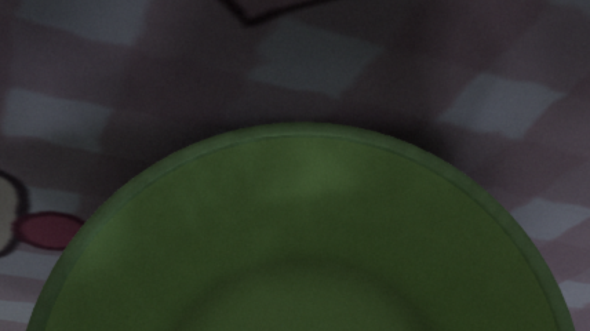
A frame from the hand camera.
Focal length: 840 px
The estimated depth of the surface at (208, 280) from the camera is 137 mm.
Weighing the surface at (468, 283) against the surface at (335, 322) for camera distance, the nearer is the surface at (468, 283).
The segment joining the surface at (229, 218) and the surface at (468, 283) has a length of 36 mm.
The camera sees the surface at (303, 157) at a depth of 112 mm.
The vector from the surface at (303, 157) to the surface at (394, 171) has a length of 12 mm.
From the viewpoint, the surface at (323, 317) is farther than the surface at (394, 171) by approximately 28 mm.
